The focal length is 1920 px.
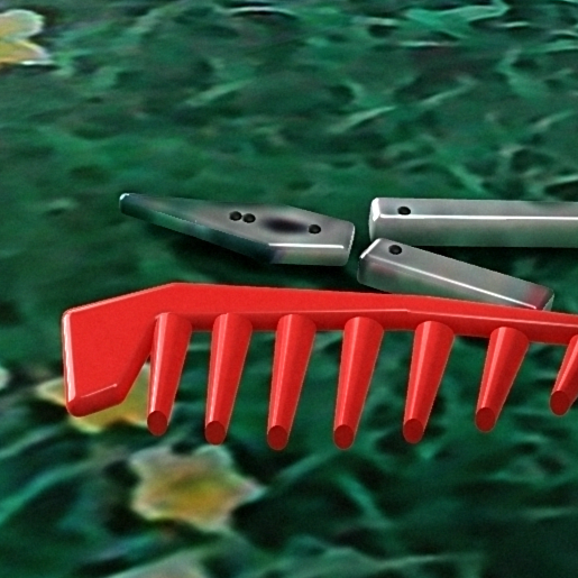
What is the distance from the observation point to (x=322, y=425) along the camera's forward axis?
19.42 inches

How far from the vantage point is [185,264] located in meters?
0.536

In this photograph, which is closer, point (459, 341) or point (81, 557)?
point (81, 557)

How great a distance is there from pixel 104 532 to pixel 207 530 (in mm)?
25

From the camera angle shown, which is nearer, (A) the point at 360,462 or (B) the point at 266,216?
(A) the point at 360,462

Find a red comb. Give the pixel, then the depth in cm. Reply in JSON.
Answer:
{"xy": [92, 377], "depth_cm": 44.0}

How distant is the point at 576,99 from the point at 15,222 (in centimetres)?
18.3

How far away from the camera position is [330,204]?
0.558 meters

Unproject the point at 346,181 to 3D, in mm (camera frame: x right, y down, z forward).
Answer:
(17, -32, 567)

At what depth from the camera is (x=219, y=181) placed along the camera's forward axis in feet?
1.848

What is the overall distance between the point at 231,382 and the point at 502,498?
83mm

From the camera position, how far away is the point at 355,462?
0.484 meters

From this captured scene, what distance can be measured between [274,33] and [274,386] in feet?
0.680

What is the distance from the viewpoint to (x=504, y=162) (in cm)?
57.8

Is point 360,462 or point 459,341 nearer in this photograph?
point 360,462

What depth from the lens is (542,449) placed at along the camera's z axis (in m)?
0.491

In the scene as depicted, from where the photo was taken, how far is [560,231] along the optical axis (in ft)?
1.781

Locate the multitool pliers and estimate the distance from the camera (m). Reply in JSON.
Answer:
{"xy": [473, 227], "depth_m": 0.540}

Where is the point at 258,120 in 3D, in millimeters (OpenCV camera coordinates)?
(-9, -51, 586)
